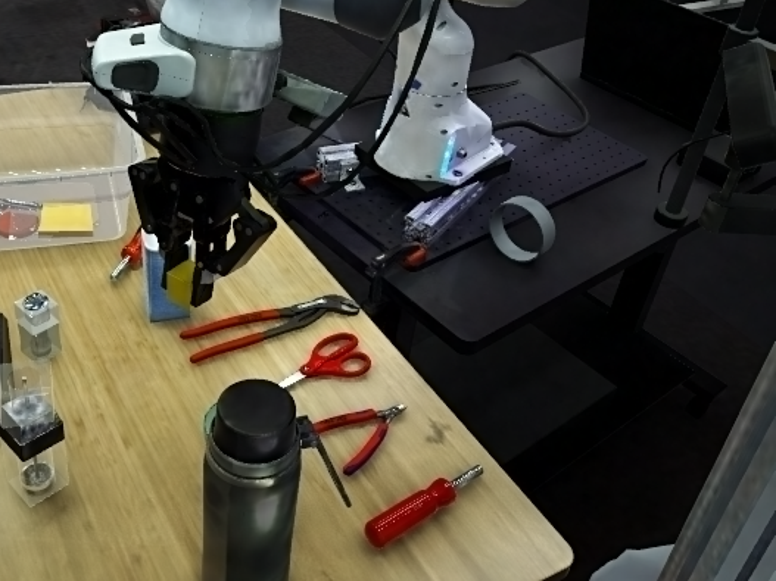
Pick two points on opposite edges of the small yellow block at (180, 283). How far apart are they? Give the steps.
True size ≈ 3.5 cm
Edges: (179, 305), (181, 263)
Size in the image = √((181 − 179)² + (305 − 263)²) = 42 px
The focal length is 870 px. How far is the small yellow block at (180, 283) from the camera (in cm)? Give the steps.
Depth = focal length × true size / size in the image = 870 × 3.5 / 42 = 72.5 cm
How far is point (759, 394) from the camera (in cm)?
65.2
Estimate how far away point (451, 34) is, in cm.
125.3
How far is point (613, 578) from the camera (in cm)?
87.4
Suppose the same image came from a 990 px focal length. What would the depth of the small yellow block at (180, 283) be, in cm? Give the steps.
Depth = focal length × true size / size in the image = 990 × 3.5 / 42 = 82.5 cm
